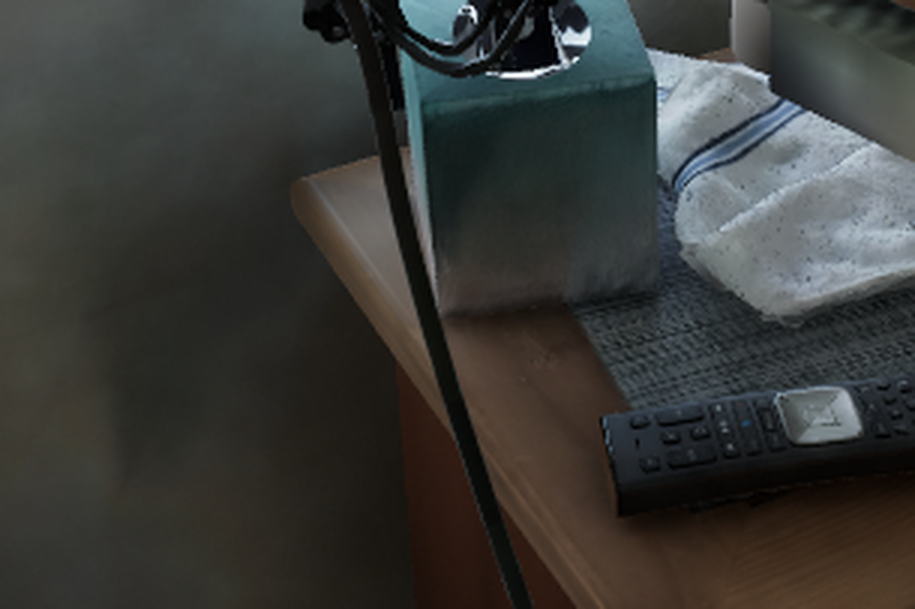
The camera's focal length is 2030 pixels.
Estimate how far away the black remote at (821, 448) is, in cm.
93.0
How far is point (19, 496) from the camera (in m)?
1.245
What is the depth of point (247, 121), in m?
1.187
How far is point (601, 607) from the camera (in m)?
0.847
